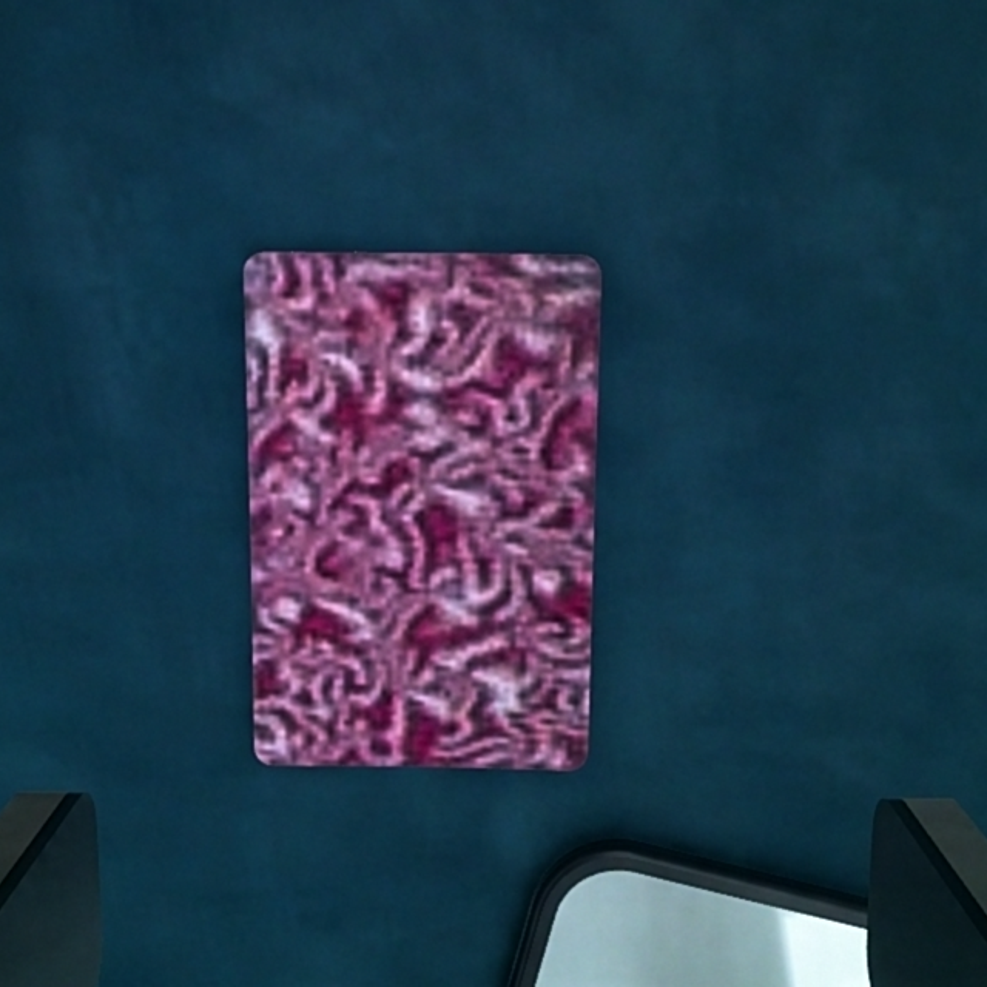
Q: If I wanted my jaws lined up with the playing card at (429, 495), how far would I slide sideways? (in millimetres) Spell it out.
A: left: nine millimetres
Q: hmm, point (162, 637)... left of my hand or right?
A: left
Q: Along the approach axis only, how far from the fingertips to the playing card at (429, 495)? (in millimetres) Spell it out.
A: ninety-four millimetres
